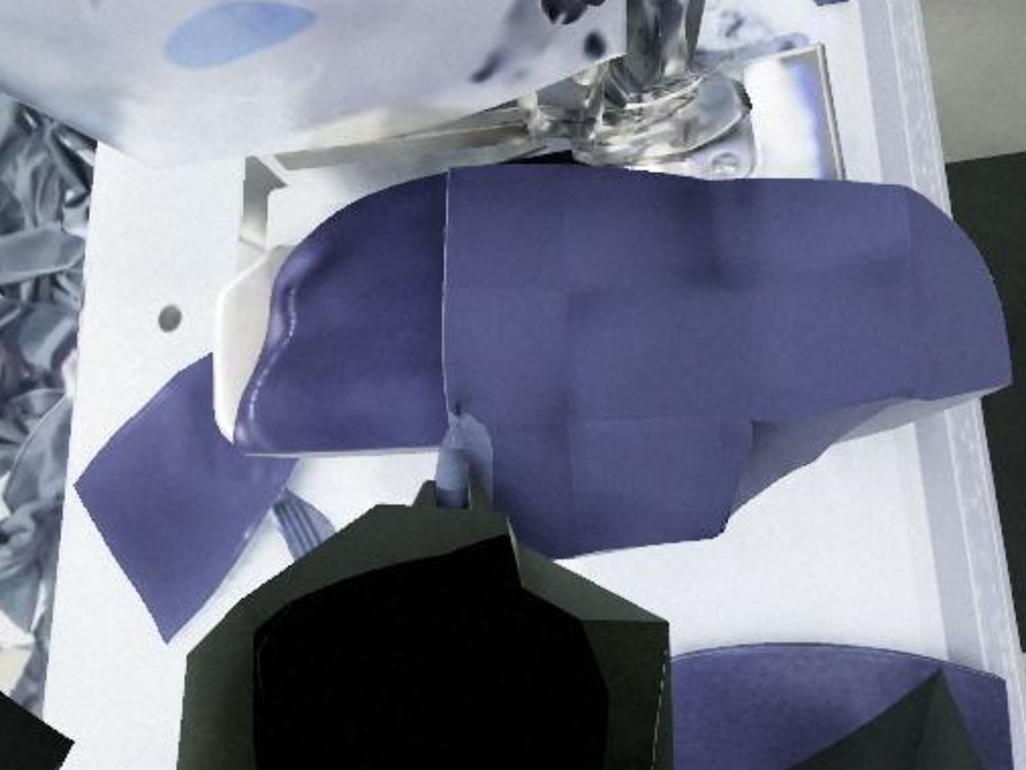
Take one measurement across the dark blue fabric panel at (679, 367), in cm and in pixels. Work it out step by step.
Real span ≈ 16.0 cm
Edge pixels: (442, 357), (1011, 382)
Span in the image = √((1011 − 442)² + (382 − 357)²) = 570 px
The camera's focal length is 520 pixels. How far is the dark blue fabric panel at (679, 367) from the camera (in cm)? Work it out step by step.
Distance from the camera = focal length × real span ÷ span in the image = 520 × 16.0 ÷ 570 = 14.6 cm
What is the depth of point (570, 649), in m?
0.023
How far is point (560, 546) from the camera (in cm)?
14.5
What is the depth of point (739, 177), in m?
0.156
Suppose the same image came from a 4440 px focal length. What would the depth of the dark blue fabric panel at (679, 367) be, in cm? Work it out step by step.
Distance from the camera = focal length × real span ÷ span in the image = 4440 × 16.0 ÷ 570 = 124.6 cm
